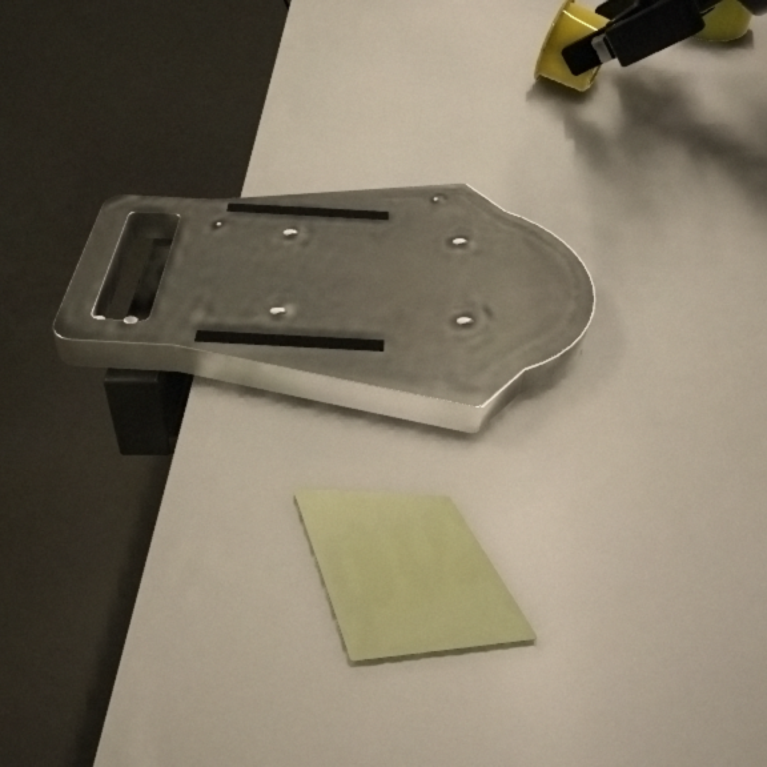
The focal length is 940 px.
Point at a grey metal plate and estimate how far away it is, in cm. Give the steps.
Location: (506, 317)
Opposite edges: (52, 327), (593, 310)
Size in pixels = sqrt((593 - 52)^2 + (327 - 310)^2) = 541 px
Actual size ≈ 28.2 cm
Distance = focal length * actual size / size in pixels = 940 * 28.2 / 541 = 49.0 cm
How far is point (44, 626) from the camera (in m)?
1.054
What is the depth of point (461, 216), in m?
0.559
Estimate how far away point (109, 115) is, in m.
1.854
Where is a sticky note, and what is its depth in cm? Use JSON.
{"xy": [392, 585], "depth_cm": 39.3}
